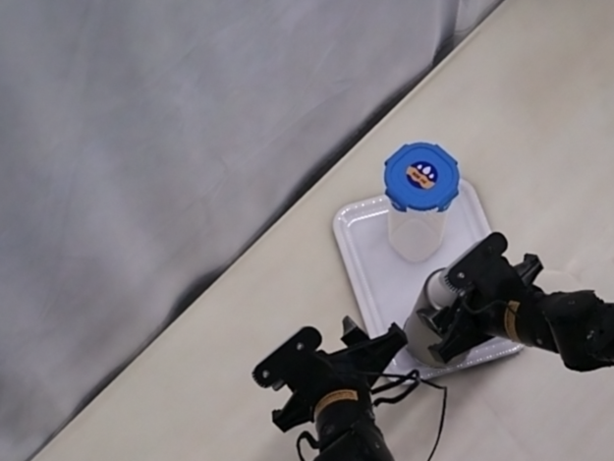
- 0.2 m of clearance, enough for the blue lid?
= yep
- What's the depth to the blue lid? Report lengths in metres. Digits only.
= 1.35
